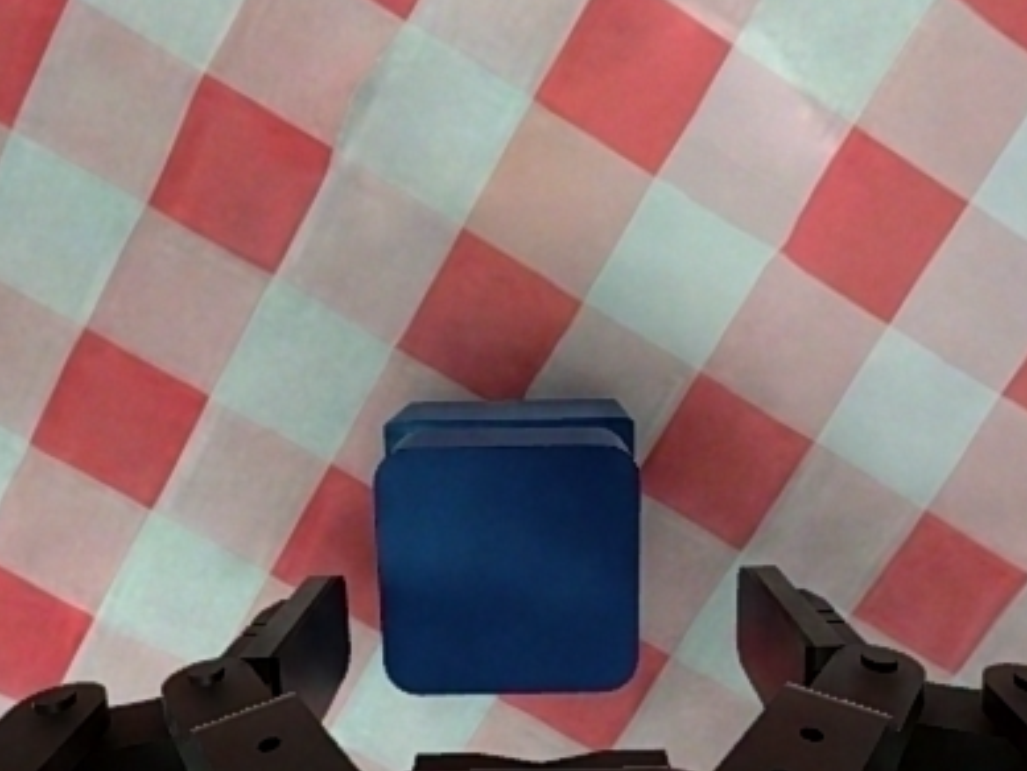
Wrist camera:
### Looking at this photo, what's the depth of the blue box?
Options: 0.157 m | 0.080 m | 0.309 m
0.157 m

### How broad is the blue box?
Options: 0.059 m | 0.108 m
0.059 m

